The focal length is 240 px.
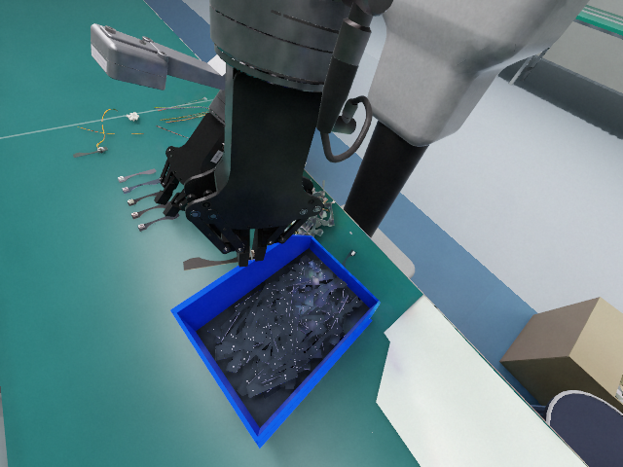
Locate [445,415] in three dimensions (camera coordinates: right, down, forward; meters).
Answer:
(0.154, 0.211, 0.280)

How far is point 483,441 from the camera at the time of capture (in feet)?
0.89

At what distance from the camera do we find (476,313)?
1279 mm

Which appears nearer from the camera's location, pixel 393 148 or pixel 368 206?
pixel 393 148

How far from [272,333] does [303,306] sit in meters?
0.05

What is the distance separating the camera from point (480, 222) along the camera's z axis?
168.6cm

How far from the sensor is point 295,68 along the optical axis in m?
0.09

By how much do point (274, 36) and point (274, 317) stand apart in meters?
0.26

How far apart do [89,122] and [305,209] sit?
0.56 metres

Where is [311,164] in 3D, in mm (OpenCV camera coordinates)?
(4, -501, 1767)

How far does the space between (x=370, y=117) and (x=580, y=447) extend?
1013mm

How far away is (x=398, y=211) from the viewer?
162.6cm

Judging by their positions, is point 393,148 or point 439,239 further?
point 439,239

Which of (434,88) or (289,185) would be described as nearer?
(289,185)

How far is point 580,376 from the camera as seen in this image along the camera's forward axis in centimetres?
87.4

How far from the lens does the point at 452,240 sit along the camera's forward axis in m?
1.55

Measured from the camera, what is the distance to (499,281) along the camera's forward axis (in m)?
1.42
